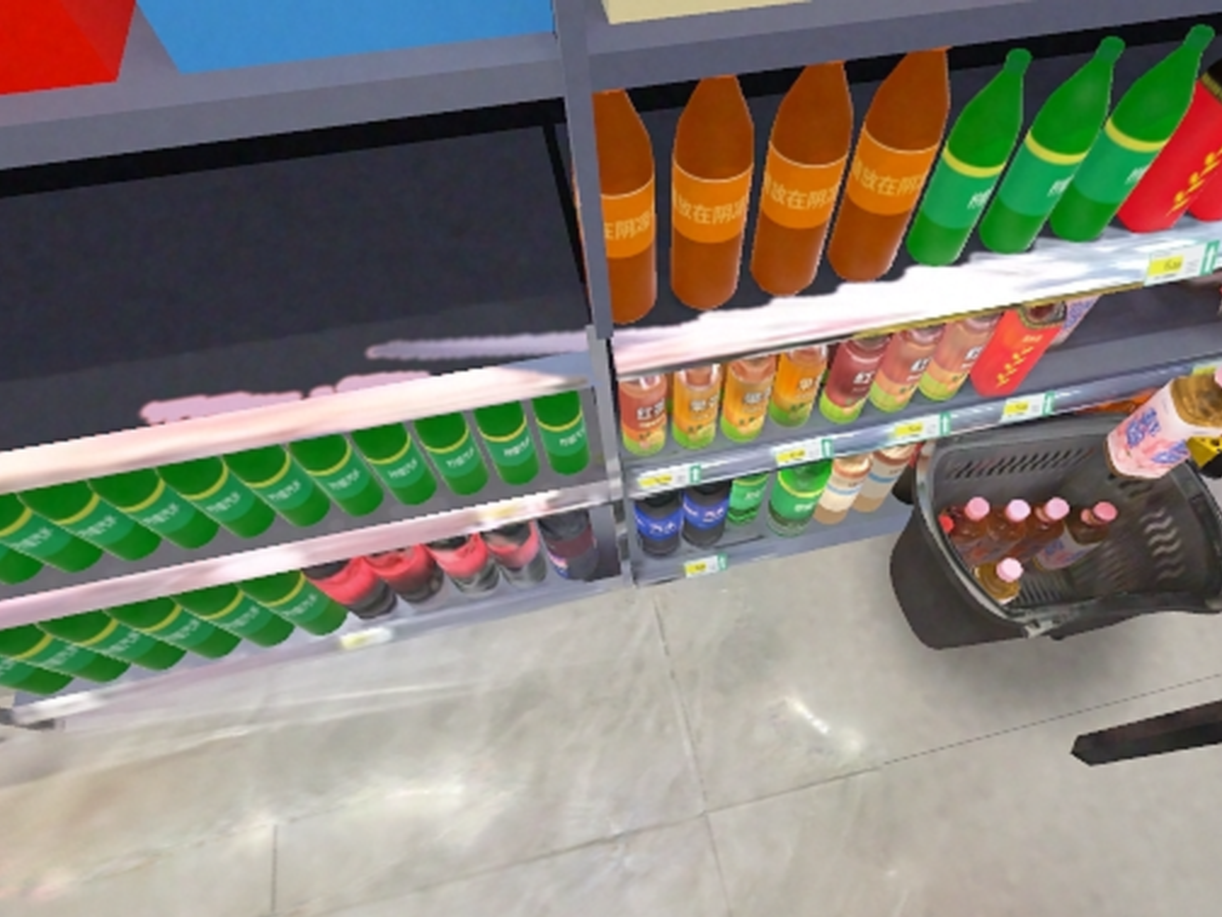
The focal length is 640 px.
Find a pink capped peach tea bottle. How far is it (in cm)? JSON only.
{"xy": [1206, 408], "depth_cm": 83.6}
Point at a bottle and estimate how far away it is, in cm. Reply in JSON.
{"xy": [891, 134], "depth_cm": 61.5}
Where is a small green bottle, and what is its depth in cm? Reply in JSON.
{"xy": [386, 462], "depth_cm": 84.7}
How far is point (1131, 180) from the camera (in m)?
0.731
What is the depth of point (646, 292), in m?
0.708
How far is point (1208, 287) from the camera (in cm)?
117.6
